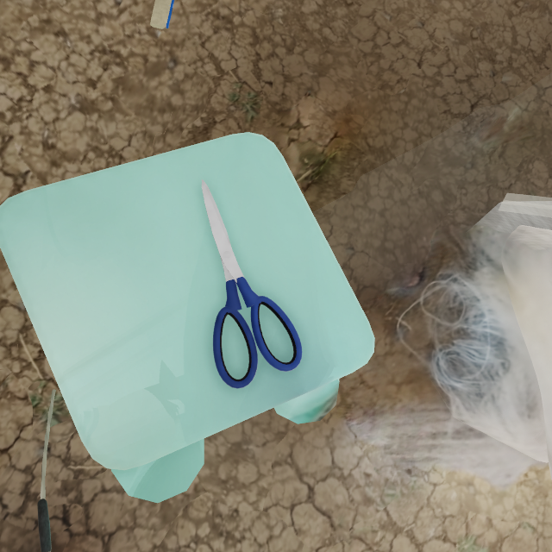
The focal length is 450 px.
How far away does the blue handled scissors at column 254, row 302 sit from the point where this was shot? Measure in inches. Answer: 14.1
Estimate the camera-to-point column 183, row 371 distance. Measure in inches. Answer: 13.6
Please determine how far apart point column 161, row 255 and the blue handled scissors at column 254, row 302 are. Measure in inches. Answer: 3.3
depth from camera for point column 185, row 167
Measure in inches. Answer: 15.0
